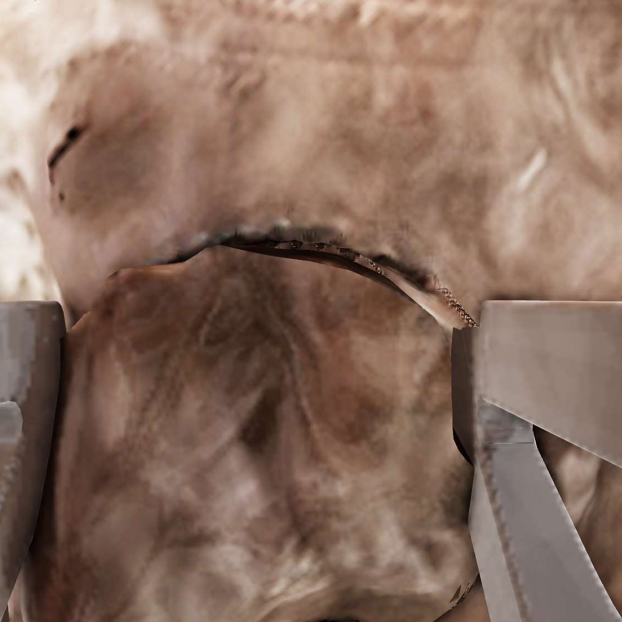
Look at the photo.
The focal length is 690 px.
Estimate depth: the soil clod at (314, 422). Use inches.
Approximately 2.9 in.
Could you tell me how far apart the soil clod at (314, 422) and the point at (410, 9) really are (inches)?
Somewhere around 1.7 in.
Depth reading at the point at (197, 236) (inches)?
Maybe 3.0 in.
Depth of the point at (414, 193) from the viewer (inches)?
Maybe 2.5 in.
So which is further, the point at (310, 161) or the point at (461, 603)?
The point at (461, 603) is more distant.
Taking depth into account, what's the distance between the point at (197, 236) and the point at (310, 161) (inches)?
~0.7 in
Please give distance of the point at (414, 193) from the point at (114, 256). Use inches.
About 1.3 in, straight-line.
